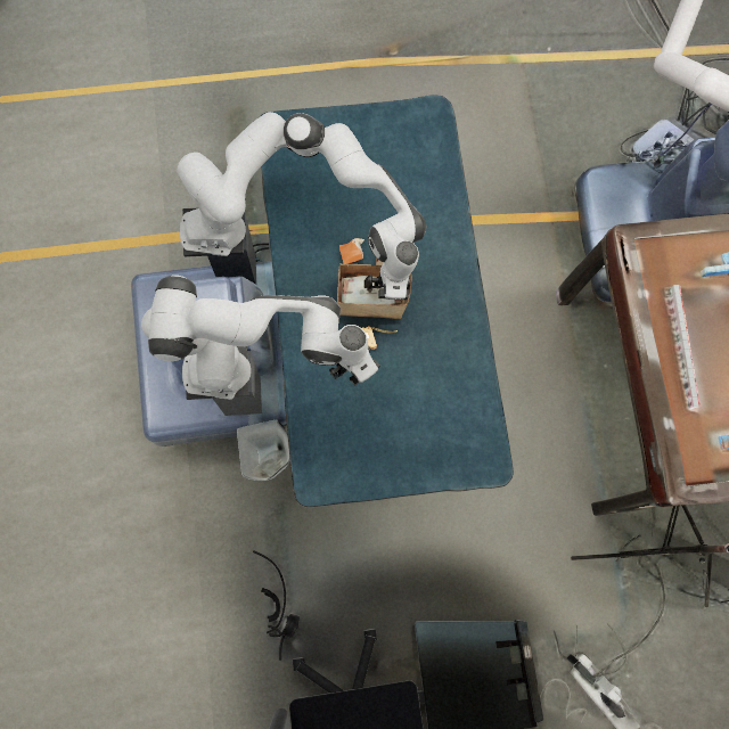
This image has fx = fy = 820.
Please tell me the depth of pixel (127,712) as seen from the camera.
3.17m
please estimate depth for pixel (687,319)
2.85m
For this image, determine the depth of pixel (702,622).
3.34m
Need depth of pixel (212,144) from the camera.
3.72m
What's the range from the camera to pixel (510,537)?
3.38m
